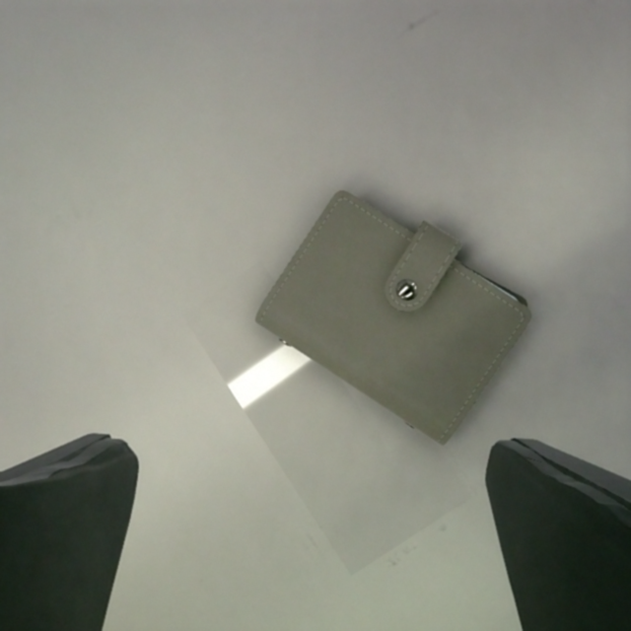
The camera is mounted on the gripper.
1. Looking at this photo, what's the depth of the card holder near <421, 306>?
33.1 centimeters.
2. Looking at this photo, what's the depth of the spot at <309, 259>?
34.1 centimeters.
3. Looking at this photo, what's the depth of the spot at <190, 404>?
37.0 centimeters.
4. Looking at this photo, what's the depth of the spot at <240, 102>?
37.4 centimeters.
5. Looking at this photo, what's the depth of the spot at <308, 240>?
34.2 centimeters.
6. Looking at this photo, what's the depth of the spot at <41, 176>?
38.7 centimeters.
